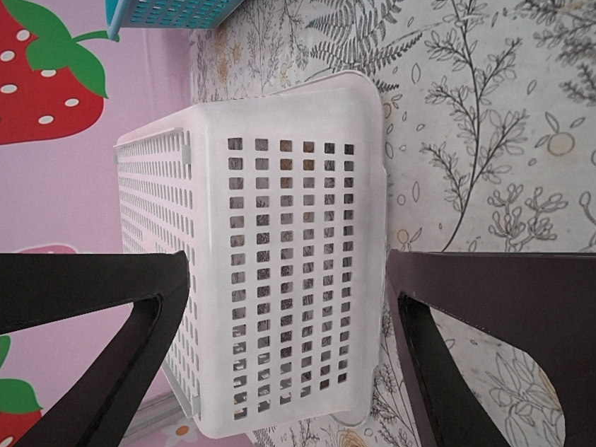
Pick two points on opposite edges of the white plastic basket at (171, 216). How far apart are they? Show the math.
Actual size ≈ 19.8 cm
Edges: (244, 97), (282, 424)
Apparent size = √((282 − 244)² + (424 − 97)²) = 329 px
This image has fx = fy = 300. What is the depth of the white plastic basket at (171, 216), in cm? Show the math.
Distance from the camera = focal length × actual size / apparent size = 300 × 19.8 / 329 = 18.1 cm
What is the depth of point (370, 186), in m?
0.197
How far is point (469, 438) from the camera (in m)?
0.051
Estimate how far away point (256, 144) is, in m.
0.311
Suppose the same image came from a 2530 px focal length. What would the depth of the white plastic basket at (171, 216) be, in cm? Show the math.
Distance from the camera = focal length × actual size / apparent size = 2530 × 19.8 / 329 = 152.3 cm
